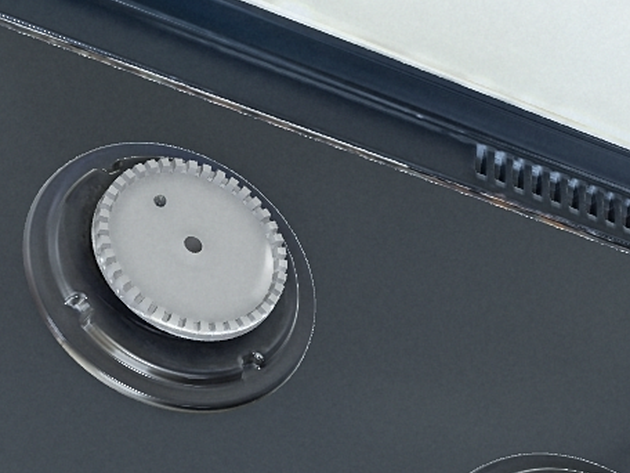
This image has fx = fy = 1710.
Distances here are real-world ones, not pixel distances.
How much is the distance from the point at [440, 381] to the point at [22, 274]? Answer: 21.8 centimeters
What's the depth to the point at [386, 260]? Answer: 88.8 centimeters
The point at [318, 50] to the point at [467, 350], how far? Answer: 18.4 centimeters
